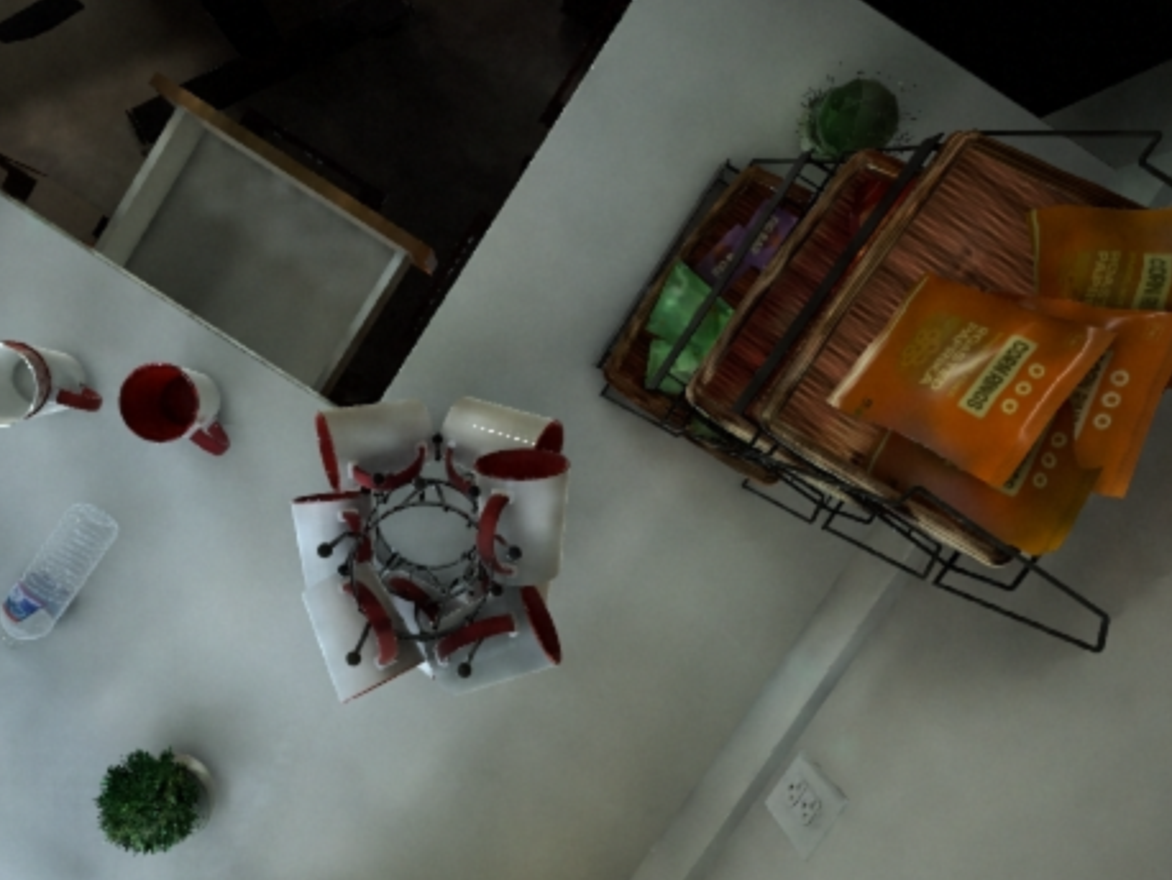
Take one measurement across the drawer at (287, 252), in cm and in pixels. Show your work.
Physical size ≈ 36.2 cm
Opposite edges: (145, 161), (380, 312)
Apparent size = √((380 - 145)² + (312 - 161)²) = 279 px
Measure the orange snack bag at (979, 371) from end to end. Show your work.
Physical size ≈ 14.7 cm
Opposite edges: (885, 324), (1056, 410)
Apparent size = √((1056 - 885)² + (410 - 324)²) = 191 px
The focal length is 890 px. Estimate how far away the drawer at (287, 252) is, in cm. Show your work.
Depth = focal length · physical size / apparent size = 890 · 36.2 / 279 = 115.5 cm
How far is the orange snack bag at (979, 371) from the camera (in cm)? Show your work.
Depth = focal length · physical size / apparent size = 890 · 14.7 / 191 = 68.5 cm
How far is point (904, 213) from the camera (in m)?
0.731
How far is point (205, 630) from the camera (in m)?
1.113
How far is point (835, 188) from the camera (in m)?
0.863
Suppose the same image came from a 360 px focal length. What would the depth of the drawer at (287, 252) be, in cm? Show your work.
Depth = focal length · physical size / apparent size = 360 · 36.2 / 279 = 46.7 cm
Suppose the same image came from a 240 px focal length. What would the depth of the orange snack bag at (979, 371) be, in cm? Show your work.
Depth = focal length · physical size / apparent size = 240 · 14.7 / 191 = 18.5 cm
